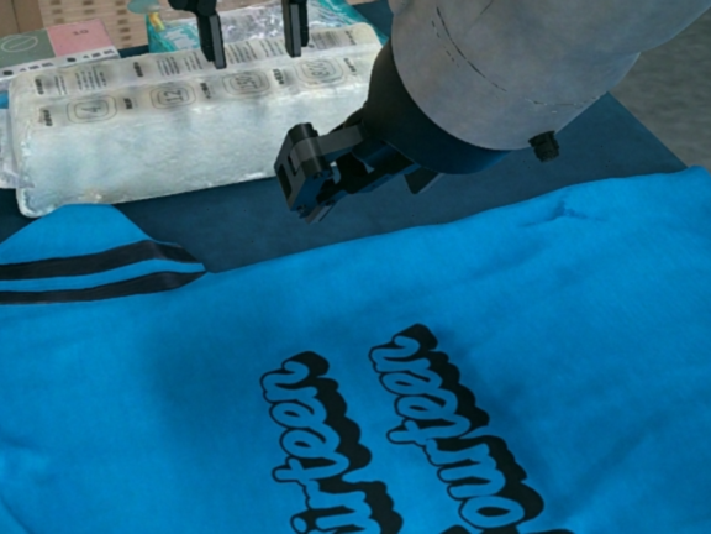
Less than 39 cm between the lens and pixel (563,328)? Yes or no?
no
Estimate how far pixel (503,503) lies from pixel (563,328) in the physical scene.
approx. 14.6 cm
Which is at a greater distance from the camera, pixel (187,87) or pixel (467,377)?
pixel (187,87)
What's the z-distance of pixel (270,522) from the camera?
approx. 62.1 cm
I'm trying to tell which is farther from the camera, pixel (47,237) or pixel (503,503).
pixel (47,237)
